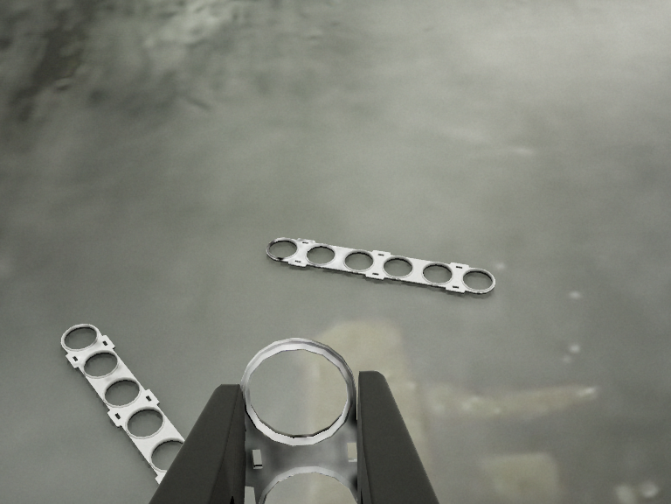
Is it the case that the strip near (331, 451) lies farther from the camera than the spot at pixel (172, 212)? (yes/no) No
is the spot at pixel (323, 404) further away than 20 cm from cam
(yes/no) Yes
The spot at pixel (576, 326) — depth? I'd estimate 37.1 cm.
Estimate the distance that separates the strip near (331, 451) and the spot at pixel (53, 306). That's roughly 29.2 cm.
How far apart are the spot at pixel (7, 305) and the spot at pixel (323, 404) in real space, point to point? Around 16.2 cm, point to point.
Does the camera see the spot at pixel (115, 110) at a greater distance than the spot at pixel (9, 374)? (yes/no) Yes
